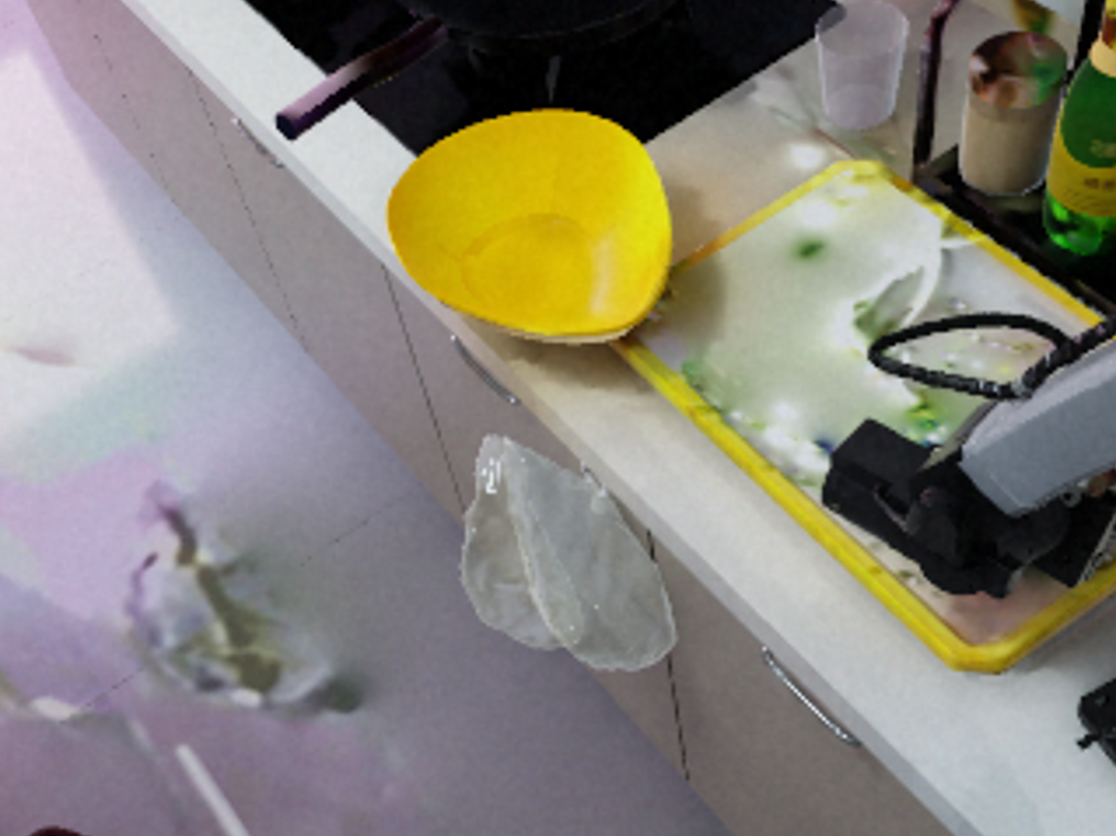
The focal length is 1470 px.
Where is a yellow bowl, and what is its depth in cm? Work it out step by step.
Pixel: (596, 215)
Opposite edges: (388, 227), (671, 227)
Apparent span = 671 - 388 = 283 px
True span ≈ 24.4 cm
Depth = focal length × true span / apparent span = 1470 × 24.4 / 283 = 126.7 cm
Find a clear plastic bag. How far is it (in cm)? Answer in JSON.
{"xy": [564, 554], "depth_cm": 129.5}
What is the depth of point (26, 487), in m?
2.326
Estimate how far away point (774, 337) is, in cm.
120.6
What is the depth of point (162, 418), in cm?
236.0
